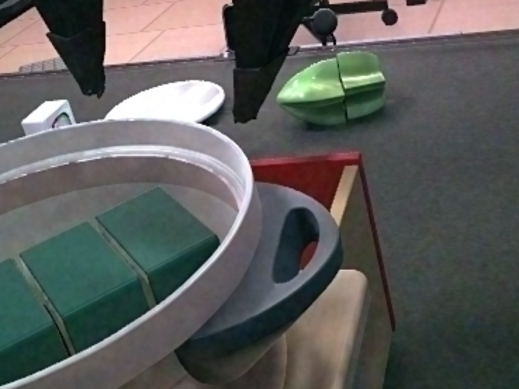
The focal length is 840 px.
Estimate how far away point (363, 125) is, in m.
0.58
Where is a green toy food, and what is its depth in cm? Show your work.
Pixel: (357, 77)
Edge pixels: (357, 52), (367, 114)
Size in the image = √((367 − 357)² + (114 − 52)²) = 63 px
Real size ≈ 4.4 cm
Distance from the camera = focal length × real size ÷ size in the image = 840 × 4.4 ÷ 63 = 58.7 cm
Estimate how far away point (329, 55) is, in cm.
71.3
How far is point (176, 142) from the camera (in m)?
0.24
